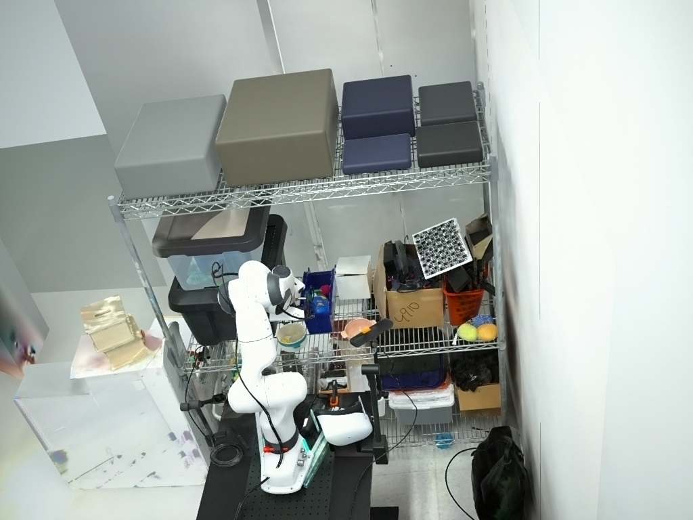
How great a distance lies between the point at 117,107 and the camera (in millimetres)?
3808

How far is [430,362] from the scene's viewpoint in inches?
144.83

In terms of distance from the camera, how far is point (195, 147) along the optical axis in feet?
9.078

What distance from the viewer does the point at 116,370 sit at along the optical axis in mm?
3301

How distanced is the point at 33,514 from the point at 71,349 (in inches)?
43.73

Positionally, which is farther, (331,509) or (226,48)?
(226,48)

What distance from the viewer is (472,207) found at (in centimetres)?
417.3

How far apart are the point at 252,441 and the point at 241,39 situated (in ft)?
5.812

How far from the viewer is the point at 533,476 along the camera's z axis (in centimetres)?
332.0

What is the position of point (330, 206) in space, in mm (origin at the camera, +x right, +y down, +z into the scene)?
(-83, -277, 4173)

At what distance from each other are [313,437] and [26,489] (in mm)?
1833

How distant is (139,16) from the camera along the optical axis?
138.59 inches

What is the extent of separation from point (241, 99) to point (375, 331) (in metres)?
0.967

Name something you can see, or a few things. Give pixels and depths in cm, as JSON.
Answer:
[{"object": "virtual reality headset", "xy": [337, 426], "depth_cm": 276.4}]

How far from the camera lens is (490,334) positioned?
3192mm

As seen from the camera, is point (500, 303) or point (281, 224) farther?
point (281, 224)

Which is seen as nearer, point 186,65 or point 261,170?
point 261,170

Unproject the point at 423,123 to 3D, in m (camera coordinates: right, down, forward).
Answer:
(0.272, -0.483, 2.842)
